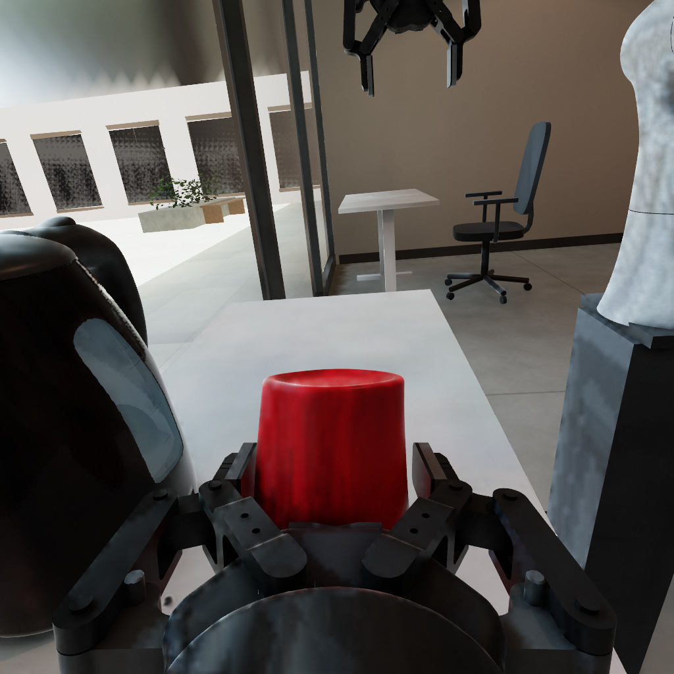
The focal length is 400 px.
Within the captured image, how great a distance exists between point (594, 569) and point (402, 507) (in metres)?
0.704

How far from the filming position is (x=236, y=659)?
63 millimetres

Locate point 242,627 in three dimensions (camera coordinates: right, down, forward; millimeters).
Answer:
(-16, 50, 68)

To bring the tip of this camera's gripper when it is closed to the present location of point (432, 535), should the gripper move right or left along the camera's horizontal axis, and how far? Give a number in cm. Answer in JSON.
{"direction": "right", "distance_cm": 2.9}

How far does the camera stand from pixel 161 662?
0.097 meters

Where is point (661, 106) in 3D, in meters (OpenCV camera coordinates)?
(0.377, -0.268, 0.464)

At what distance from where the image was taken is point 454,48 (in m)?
0.436

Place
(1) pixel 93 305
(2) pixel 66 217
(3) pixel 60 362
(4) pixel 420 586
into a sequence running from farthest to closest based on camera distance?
(2) pixel 66 217
(1) pixel 93 305
(3) pixel 60 362
(4) pixel 420 586

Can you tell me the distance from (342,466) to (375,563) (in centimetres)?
4.6

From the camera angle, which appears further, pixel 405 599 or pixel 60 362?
pixel 60 362

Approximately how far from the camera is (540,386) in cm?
176.9

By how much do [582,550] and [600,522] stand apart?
0.081 metres

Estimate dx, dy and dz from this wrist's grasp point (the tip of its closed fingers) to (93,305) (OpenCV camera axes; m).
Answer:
(-0.135, -0.078, 0.023)

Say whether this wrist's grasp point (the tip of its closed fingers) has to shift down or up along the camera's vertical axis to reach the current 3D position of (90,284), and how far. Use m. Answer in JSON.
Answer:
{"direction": "up", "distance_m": 0.090}

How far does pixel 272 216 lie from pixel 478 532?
58.38 inches

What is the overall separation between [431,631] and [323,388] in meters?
0.090

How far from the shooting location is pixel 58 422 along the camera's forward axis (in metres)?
0.201

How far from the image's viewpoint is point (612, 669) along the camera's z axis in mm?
193

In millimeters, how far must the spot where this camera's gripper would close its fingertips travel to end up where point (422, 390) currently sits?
258

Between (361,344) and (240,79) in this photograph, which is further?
(240,79)

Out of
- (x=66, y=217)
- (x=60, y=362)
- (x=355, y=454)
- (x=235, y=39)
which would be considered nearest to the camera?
(x=355, y=454)

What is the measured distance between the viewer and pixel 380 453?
15.6 cm

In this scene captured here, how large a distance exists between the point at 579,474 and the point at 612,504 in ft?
0.205

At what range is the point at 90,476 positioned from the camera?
0.216 m

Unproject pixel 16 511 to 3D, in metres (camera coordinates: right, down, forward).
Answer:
(-0.159, 0.087, 0.198)

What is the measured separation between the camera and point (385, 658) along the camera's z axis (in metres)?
0.060

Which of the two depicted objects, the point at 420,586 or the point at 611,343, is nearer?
the point at 420,586
